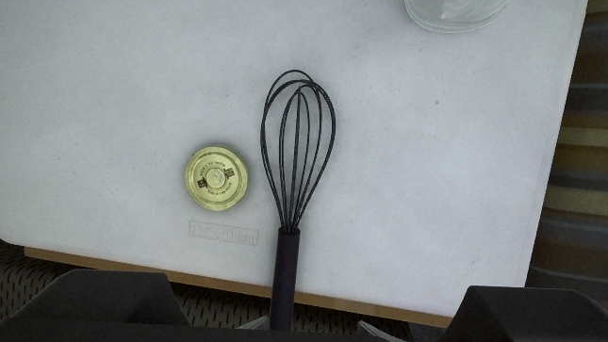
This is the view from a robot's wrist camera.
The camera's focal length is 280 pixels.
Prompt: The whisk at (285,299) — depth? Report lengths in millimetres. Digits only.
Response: 276

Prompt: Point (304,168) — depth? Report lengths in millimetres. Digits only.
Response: 274

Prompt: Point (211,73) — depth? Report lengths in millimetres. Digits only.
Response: 276

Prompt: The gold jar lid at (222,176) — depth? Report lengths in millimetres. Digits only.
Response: 278

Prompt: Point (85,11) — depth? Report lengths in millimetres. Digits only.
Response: 281

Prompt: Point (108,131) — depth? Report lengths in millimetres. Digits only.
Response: 297

